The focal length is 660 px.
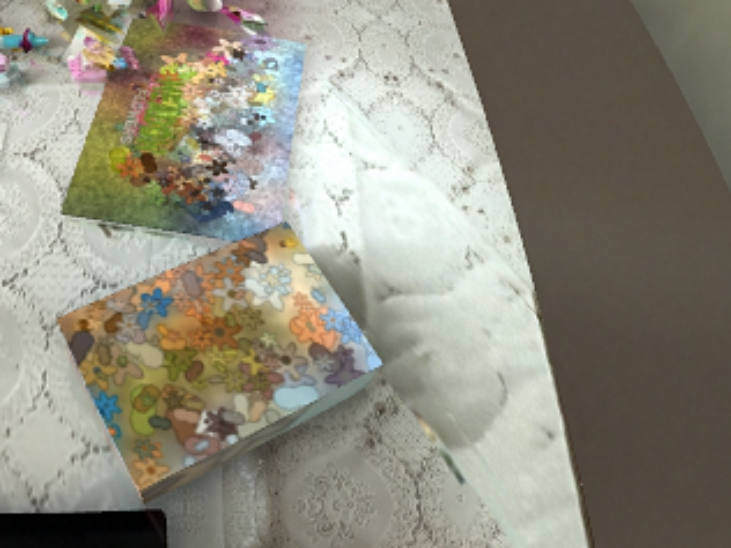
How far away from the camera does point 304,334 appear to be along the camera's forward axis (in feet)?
1.733

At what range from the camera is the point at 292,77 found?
747 millimetres

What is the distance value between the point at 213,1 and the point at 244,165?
250mm

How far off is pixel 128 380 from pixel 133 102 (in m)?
0.343

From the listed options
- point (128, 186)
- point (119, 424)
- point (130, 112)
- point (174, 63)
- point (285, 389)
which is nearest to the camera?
point (119, 424)

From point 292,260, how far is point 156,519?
0.790ft

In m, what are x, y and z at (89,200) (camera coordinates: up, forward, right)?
(0.073, 0.600, -0.266)

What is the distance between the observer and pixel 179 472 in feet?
1.488

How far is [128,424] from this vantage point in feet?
1.493

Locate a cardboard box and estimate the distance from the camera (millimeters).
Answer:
(202, 334), 506 millimeters

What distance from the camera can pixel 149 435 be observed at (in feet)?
1.493

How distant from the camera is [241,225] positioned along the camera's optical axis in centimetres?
62.7

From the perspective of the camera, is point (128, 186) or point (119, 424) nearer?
point (119, 424)

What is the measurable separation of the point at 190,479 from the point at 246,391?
0.286ft

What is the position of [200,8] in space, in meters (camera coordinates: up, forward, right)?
(0.330, 0.758, -0.201)

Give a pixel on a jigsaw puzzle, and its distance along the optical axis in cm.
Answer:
(156, 165), 63.9 cm

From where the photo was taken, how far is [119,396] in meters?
0.464

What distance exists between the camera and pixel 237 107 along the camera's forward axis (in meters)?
0.703

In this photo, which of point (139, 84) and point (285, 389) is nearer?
point (285, 389)
